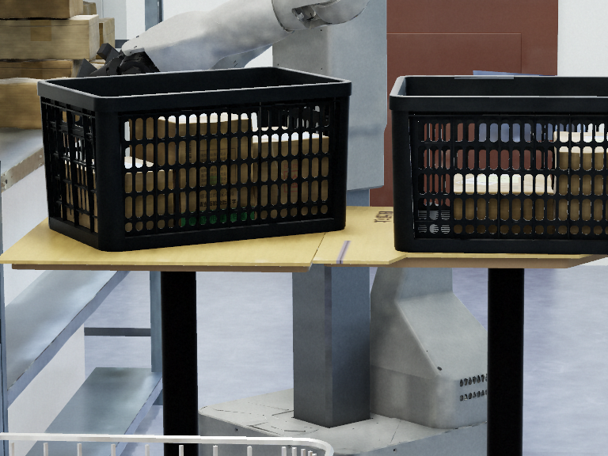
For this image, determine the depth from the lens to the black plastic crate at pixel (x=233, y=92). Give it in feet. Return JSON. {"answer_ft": 12.5}
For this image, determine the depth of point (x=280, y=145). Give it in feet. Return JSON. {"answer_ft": 12.7}
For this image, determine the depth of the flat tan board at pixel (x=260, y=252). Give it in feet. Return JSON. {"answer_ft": 12.3}
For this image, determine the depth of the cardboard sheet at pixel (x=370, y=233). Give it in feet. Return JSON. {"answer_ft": 12.8}
